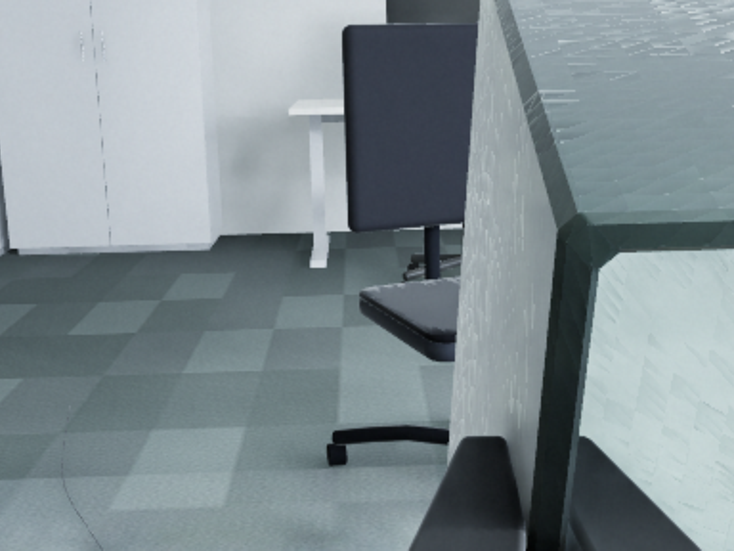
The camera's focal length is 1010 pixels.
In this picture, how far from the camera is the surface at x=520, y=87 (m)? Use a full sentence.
The distance between the lens and the surface at x=520, y=87 is 0.086 m.
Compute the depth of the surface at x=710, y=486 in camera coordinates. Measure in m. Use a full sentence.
The camera is separated from the surface at x=710, y=486 by 0.168 m.
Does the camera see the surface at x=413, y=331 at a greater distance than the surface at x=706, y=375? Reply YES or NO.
YES
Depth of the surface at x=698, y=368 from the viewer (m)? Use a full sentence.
Along the camera's viewing axis, the surface at x=698, y=368 is 0.156 m out.
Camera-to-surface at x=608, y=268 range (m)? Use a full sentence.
The surface at x=608, y=268 lies at roughly 0.148 m from the camera.
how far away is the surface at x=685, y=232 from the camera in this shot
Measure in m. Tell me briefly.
The surface at x=685, y=232 is at a depth of 0.063 m.
